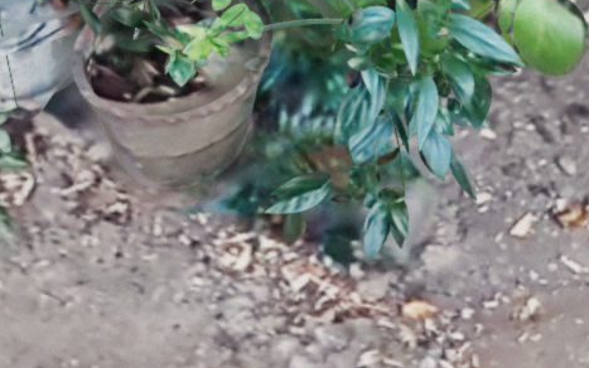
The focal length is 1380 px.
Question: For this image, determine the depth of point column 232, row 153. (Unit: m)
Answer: 1.60m.

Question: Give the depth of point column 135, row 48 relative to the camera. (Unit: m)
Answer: 1.53m.

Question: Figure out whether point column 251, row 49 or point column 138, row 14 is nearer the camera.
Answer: Point column 138, row 14.

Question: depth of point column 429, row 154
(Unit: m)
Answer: 1.29m.

